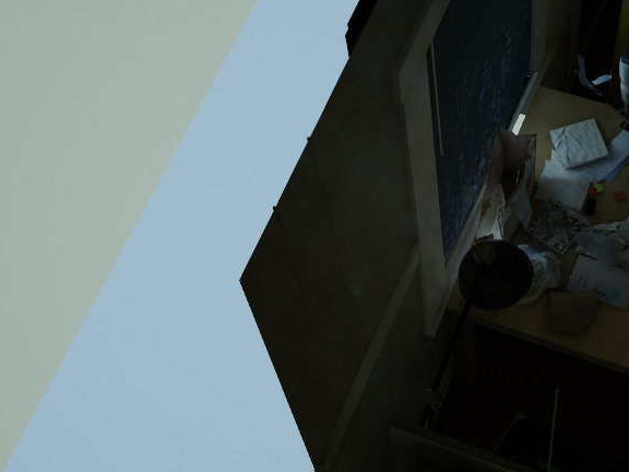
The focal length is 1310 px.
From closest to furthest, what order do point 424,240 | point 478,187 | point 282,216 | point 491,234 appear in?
point 282,216, point 424,240, point 491,234, point 478,187

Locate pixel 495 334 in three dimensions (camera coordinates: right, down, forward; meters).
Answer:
(0.687, 0.376, 4.988)

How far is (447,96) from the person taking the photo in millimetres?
3600

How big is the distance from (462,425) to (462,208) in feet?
3.175

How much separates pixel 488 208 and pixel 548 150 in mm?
407

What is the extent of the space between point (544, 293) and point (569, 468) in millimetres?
566

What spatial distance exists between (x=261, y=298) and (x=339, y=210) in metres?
0.403

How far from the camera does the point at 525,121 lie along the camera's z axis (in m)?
4.537

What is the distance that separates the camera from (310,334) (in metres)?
3.039

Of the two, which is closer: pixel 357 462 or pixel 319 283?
pixel 319 283

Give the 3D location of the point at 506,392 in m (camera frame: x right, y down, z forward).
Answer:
(0.712, 0.582, 4.875)

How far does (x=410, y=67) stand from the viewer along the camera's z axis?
306.3 centimetres

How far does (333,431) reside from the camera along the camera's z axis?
352.6cm

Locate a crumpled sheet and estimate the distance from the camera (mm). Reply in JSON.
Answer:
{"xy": [588, 247], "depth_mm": 4208}

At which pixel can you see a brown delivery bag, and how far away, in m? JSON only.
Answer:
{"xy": [511, 169], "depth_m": 4.431}

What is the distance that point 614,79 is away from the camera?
4.987m

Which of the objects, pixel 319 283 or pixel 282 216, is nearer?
pixel 282 216

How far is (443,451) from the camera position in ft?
9.406

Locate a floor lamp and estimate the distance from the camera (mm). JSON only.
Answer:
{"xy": [498, 274], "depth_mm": 3637}

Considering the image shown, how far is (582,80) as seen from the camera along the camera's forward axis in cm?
406.0
